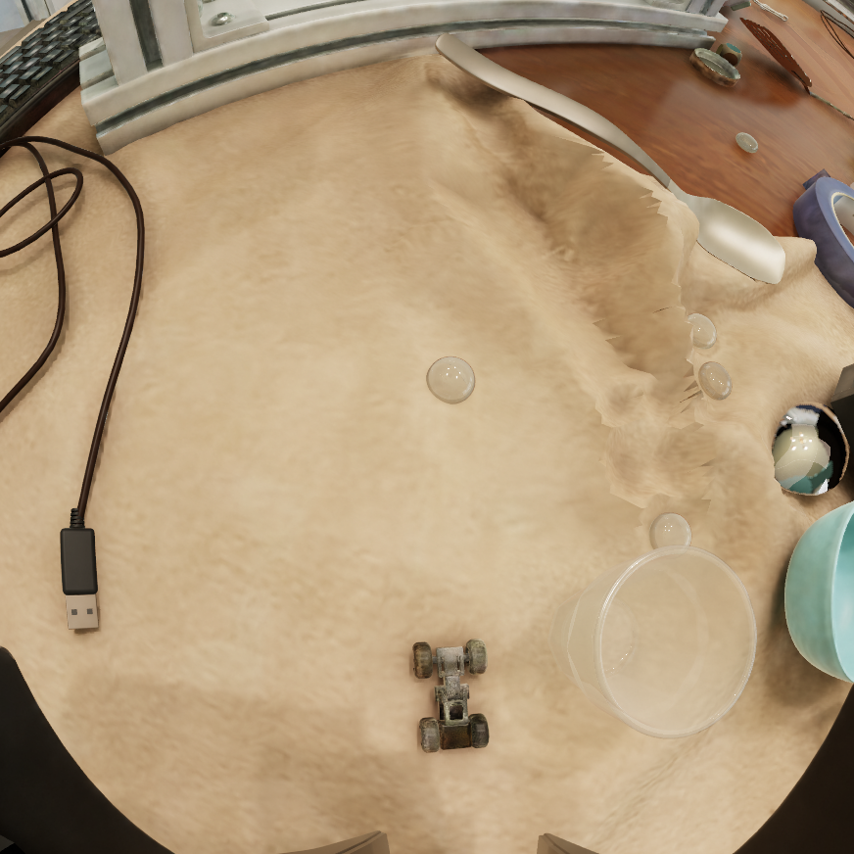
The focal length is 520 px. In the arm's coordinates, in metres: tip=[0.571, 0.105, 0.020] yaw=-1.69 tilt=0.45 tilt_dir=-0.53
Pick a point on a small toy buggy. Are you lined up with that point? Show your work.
Small toy buggy: at (455, 711)
Going straight down, the gripper lands at: (437, 780)
Gap right in the image ≈ 0.006 m
Gap up in the image ≈ 0.025 m
Image right, in the arm's axes = (cos(yaw), sin(yaw)) = (cos(-1.69), sin(-1.69)) = (-0.119, -0.993)
Image up, in the arm's axes = (-sin(yaw), cos(yaw)) = (0.993, -0.119)
Move = gap right · image right + gap up · image up = 0.006 · (-0.119, -0.993) + 0.025 · (0.993, -0.119) = (0.024, -0.009) m
Goal = tip + move = (0.571, 0.105) + (0.024, -0.009) = (0.595, 0.096) m
Distance to move = √(0.024² + (-0.009)²) = 0.026 m
Lined up (within 0.02 m)? 0.026 ≥ 0.02, so no
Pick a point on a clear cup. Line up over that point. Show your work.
Clear cup: at (692, 640)
Going straight down, the gripper lands at: (437, 780)
Gap right in the image ≈ 0.077 m
Gap up in the image ≈ 0.047 m
Image right, in the arm's axes = (cos(yaw), sin(yaw)) = (cos(-1.69), sin(-1.69)) = (-0.119, -0.993)
Image up, in the arm's axes = (-sin(yaw), cos(yaw)) = (0.993, -0.119)
Move = gap right · image right + gap up · image up = 0.077 · (-0.119, -0.993) + 0.047 · (0.993, -0.119) = (0.038, -0.082) m
Goal = tip + move = (0.571, 0.105) + (0.038, -0.082) = (0.609, 0.023) m
Distance to move = √(0.038² + (-0.082)²) = 0.090 m
Lined up before moving (within 0.02 m)? 0.090 ≥ 0.02, so no
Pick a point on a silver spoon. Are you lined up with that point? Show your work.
Silver spoon: at (764, 252)
Going straight down, the gripper lands at: (437, 780)
Gap right in the image ≈ 0.166 m
Gap up in the image ≈ 0.232 m
Image right, in the arm's axes = (cos(yaw), sin(yaw)) = (cos(-1.69), sin(-1.69)) = (-0.119, -0.993)
Image up, in the arm's axes = (-sin(yaw), cos(yaw)) = (0.993, -0.119)
Move = gap right · image right + gap up · image up = 0.166 · (-0.119, -0.993) + 0.232 · (0.993, -0.119) = (0.211, -0.192) m
Goal = tip + move = (0.571, 0.105) + (0.211, -0.192) = (0.782, -0.087) m
Distance to move = √(0.211² + (-0.192)²) = 0.285 m
Lined up (within 0.02 m)? 0.285 ≥ 0.02, so no
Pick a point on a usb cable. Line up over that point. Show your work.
Usb cable: at (76, 581)
Going straight down, the gripper lands at: (437, 780)
Gap right in the image ≈ -0.129 m
Gap up in the image ≈ 0.060 m
Image right, in the arm's axes = (cos(yaw), sin(yaw)) = (cos(-1.69), sin(-1.69)) = (-0.119, -0.993)
Image up, in the arm's axes = (-sin(yaw), cos(yaw)) = (0.993, -0.119)
Move = gap right · image right + gap up · image up = -0.129 · (-0.119, -0.993) + 0.060 · (0.993, -0.119) = (0.075, 0.121) m
Goal = tip + move = (0.571, 0.105) + (0.075, 0.121) = (0.646, 0.226) m
Distance to move = √(0.075² + 0.121²) = 0.142 m
Lined up before moving (within 0.02 m)? 0.142 ≥ 0.02, so no
